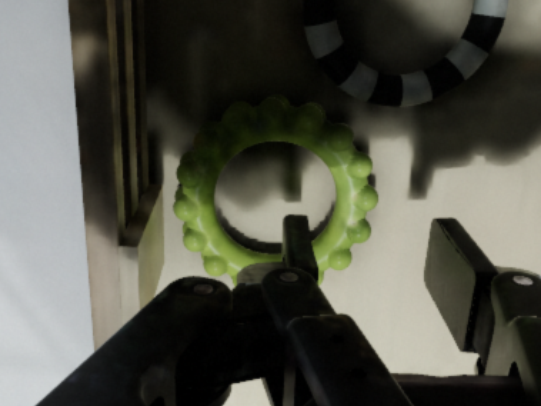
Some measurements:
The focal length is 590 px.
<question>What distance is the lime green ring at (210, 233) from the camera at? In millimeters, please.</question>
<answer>196 mm</answer>
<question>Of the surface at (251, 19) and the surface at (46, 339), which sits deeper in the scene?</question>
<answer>the surface at (46, 339)</answer>
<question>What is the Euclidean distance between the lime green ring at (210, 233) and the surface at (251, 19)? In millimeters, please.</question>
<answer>70 mm</answer>
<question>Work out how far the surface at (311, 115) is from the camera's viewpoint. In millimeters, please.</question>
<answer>182 mm</answer>
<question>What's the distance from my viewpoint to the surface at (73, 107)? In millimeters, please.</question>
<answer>193 mm</answer>
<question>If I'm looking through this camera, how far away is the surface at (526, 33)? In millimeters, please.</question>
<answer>188 mm</answer>
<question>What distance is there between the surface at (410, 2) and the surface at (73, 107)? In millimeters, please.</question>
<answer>113 mm</answer>
